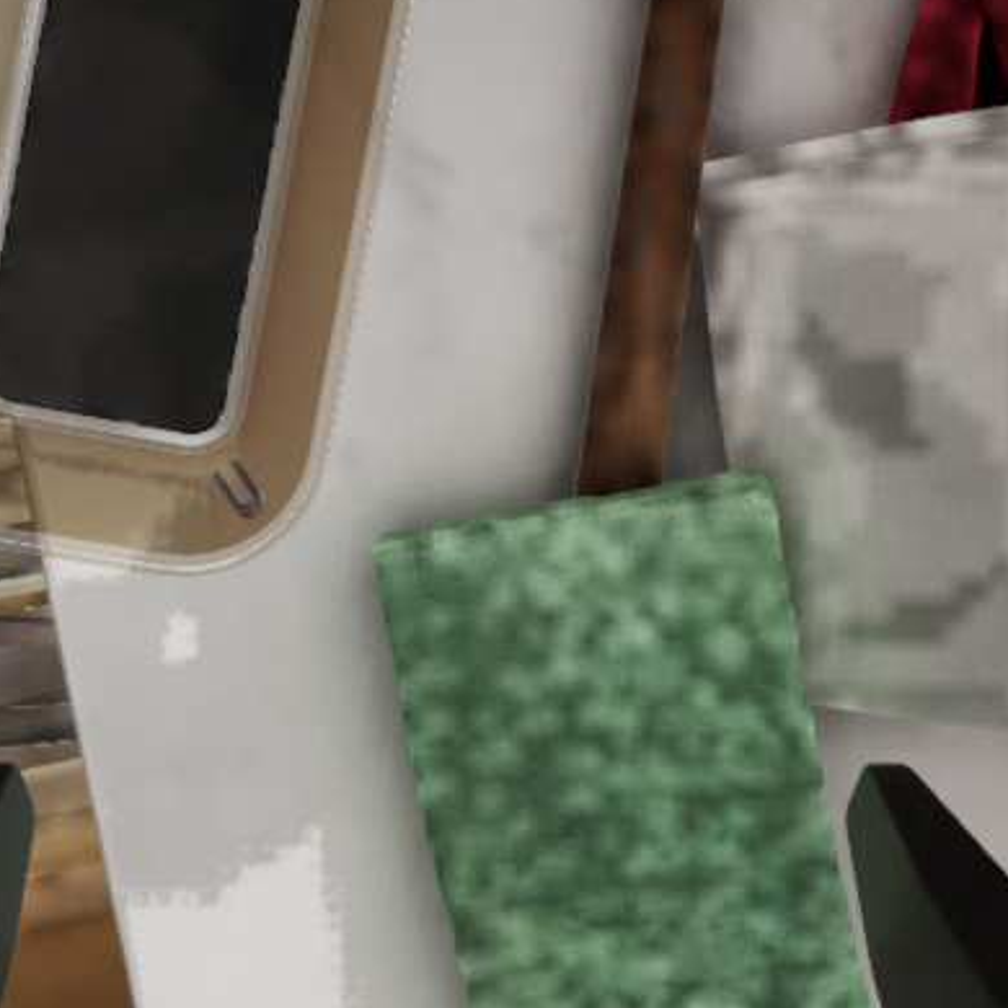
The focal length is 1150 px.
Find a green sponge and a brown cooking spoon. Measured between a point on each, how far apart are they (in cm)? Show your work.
Green sponge: pixel (621, 750), depth ~ 19.6 cm
Brown cooking spoon: pixel (675, 40), depth ~ 20.4 cm
Offset in the image plane ~ 12.5 cm
Depth offset = 20.4 - 19.6 = 0.8 cm
Total distance = sqrt(offset in the image plane**2 + depth offset**2) = sqrt(12.5**2 + 0.8**2) = 12.5 cm
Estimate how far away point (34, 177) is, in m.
0.199
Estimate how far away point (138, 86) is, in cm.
20.1
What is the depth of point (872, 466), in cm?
19.6
